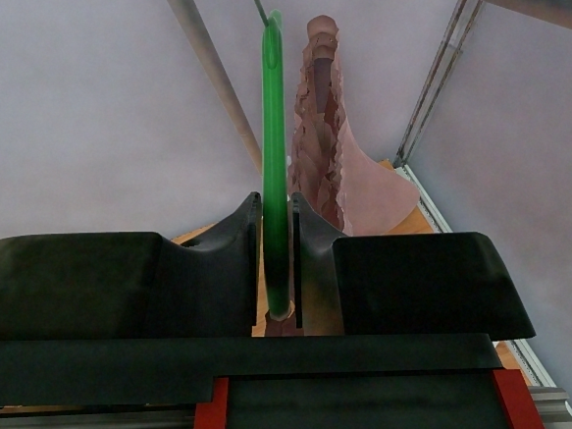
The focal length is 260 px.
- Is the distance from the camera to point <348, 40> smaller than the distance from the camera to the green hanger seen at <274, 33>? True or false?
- False
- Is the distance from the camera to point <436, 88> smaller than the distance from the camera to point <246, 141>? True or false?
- False
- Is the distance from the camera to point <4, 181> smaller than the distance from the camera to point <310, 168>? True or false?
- False
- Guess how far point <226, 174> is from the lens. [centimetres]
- ~54.1 centimeters
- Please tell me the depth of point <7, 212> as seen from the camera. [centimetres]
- ~44.6 centimeters
